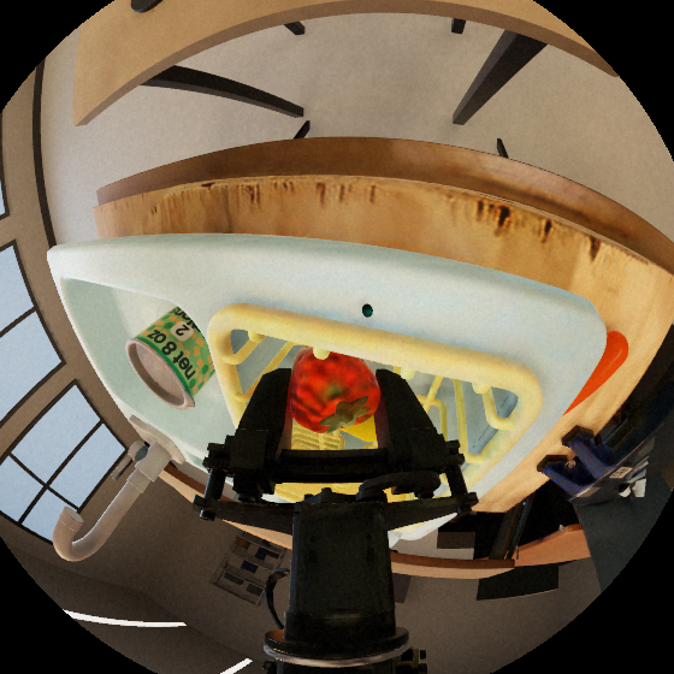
Find the distance between the surface at x=253, y=437 and the camera.
a) 58 mm b) 85 mm
b
Let me know whether the faucet spout at x=139, y=483 is farther from the camera than 100 mm.
a) Yes b) No
a
Taking depth into account, what's the distance between the faucet spout at x=139, y=483 and the surface at x=210, y=255?
a) 115 mm b) 273 mm c) 177 mm
b
